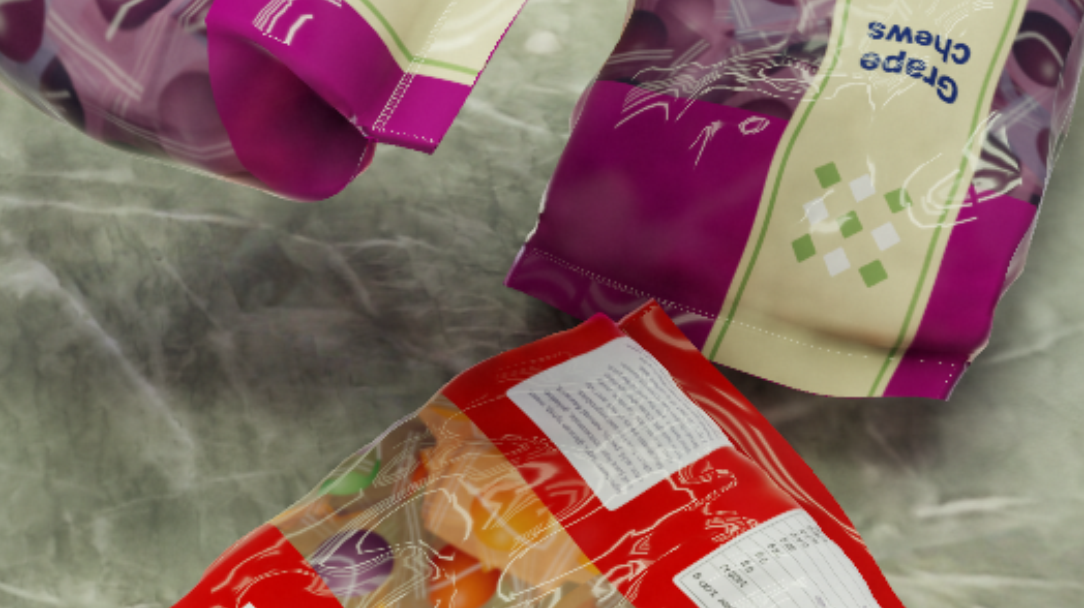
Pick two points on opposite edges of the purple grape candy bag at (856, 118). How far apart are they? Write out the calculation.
Physical size: about 12.2 cm
Endpoints: (618, 41), (1048, 181)
Apparent size = sqrt((1048 - 618)^2 + (181 - 41)^2) = 452 px
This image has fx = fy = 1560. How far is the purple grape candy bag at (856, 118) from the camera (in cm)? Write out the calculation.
Distance = focal length * physical size / apparent size = 1560 * 12.2 / 452 = 42.1 cm
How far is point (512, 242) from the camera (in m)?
0.484
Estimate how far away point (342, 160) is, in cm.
29.6
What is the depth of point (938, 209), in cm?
40.1
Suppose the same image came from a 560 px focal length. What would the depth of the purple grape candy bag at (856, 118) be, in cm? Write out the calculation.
Distance = focal length * physical size / apparent size = 560 * 12.2 / 452 = 15.1 cm
